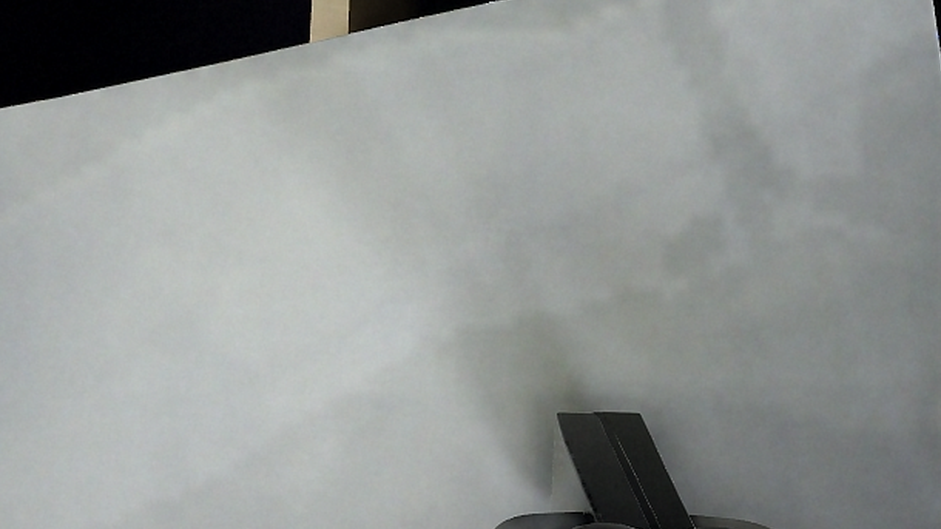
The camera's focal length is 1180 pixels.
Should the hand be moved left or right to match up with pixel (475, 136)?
Going by the photo, left.
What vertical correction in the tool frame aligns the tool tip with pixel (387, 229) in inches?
Pixel (387, 229) is 1.0 inches up.
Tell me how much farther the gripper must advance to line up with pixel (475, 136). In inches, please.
1.7 inches in the pointing direction.
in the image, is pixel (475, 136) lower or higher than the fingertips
Pixel (475, 136) is higher in the image.
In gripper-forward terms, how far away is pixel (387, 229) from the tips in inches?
1.6 inches ahead.
